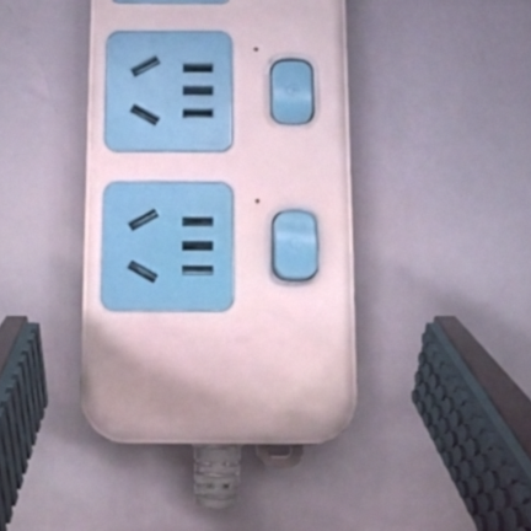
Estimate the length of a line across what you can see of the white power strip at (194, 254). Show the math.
Real size ≈ 7.0 cm
Opposite edges: (83, 254), (353, 254)
Size in pixels = 353 − 83 = 270 px
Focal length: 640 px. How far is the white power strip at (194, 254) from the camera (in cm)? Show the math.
Depth = focal length × real size / size in pixels = 640 × 7.0 / 270 = 16.6 cm
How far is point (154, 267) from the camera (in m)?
0.17
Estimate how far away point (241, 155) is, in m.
0.17
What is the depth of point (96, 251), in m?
0.17
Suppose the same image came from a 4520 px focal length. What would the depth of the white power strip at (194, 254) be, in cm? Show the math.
Depth = focal length × real size / size in pixels = 4520 × 7.0 / 270 = 117.2 cm
